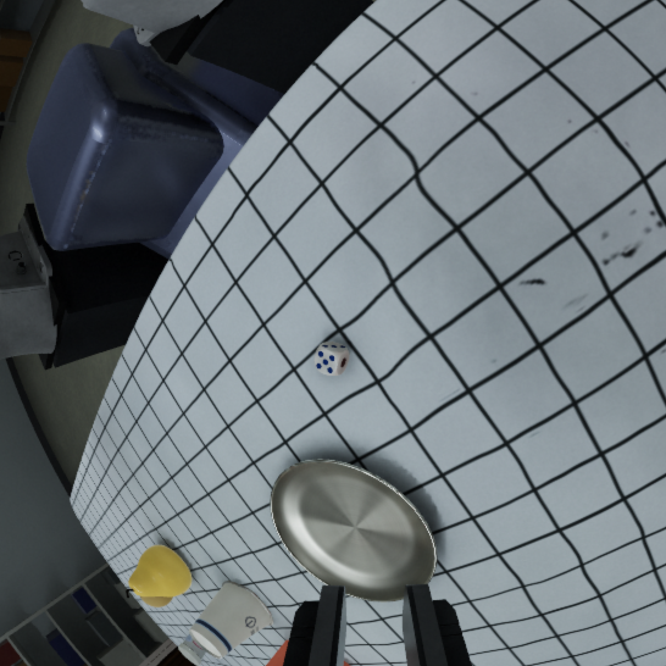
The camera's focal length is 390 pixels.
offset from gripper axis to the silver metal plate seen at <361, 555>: Left 6 mm, down 110 mm
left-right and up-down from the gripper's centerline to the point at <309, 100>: Left 37 mm, up 214 mm
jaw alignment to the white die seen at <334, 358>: Left 20 mm, up 54 mm
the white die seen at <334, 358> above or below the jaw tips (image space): Above
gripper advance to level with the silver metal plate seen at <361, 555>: 164 mm
